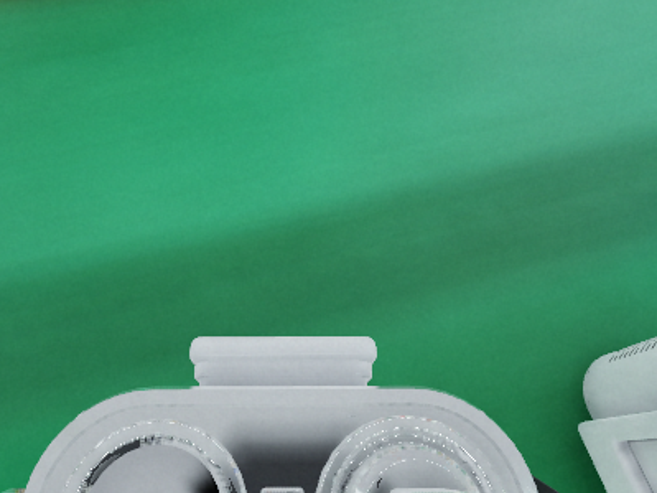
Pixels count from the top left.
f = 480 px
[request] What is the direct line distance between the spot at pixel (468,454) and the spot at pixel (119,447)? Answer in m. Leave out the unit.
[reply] 0.050
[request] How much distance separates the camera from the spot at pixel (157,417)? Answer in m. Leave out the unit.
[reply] 0.069
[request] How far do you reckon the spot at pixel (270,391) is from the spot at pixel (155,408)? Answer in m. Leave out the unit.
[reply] 0.017
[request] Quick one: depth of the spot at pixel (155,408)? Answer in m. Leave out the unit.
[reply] 0.070
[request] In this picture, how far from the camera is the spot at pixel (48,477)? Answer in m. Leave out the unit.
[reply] 0.064
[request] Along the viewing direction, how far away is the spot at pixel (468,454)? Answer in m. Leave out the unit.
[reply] 0.069
